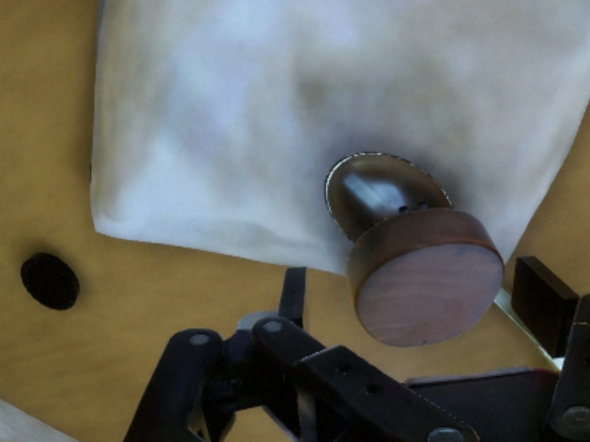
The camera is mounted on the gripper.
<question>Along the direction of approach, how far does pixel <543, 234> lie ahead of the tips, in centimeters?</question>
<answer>1.2 centimeters</answer>
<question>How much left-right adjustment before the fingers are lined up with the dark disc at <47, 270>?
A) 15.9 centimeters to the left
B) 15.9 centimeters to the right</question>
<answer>A</answer>
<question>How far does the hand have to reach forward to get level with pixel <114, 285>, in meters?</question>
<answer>0.019 meters</answer>
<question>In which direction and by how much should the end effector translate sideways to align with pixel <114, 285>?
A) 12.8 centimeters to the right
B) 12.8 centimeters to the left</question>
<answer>B</answer>
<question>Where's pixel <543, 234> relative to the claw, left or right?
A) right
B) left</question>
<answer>A</answer>
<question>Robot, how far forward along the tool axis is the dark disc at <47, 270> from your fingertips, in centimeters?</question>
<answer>1.2 centimeters</answer>
